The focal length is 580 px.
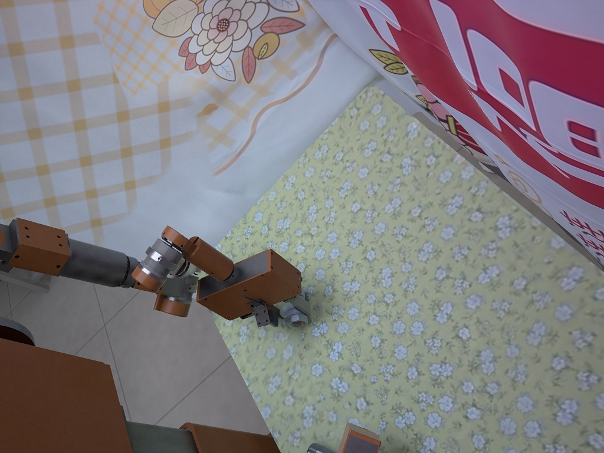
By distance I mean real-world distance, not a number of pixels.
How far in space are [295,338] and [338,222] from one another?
24.1 cm

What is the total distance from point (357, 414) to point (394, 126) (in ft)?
1.822

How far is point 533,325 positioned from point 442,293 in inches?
6.12

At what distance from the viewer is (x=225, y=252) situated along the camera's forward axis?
1.293 meters

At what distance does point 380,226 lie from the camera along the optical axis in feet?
3.552

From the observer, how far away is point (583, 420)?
0.780 m

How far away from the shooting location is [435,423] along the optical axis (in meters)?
0.890

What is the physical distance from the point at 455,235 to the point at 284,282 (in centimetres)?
30.7

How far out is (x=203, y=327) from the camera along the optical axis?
2280 millimetres

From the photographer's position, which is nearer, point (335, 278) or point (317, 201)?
point (335, 278)

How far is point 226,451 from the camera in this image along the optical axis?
96.7 cm

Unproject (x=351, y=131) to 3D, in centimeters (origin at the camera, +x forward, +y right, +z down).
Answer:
(121.3, 10.5, -20.1)

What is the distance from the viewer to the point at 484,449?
2.745ft

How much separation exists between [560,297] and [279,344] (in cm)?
51.5

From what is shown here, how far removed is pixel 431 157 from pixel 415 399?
1.440ft

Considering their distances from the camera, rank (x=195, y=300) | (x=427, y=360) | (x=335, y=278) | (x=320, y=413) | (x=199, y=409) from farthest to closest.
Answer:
(x=195, y=300) > (x=199, y=409) > (x=335, y=278) > (x=320, y=413) > (x=427, y=360)

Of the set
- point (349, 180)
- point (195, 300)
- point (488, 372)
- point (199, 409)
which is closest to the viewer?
point (488, 372)

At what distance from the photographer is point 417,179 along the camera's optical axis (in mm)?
1075

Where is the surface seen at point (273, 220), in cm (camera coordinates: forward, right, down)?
(124.4, -6.1, -1.2)

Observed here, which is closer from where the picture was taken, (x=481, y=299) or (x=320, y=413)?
(x=481, y=299)

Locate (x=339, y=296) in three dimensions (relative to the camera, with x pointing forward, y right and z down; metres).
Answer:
(1.077, 0.070, 0.131)

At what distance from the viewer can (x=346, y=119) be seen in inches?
48.57

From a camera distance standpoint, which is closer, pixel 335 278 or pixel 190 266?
pixel 190 266
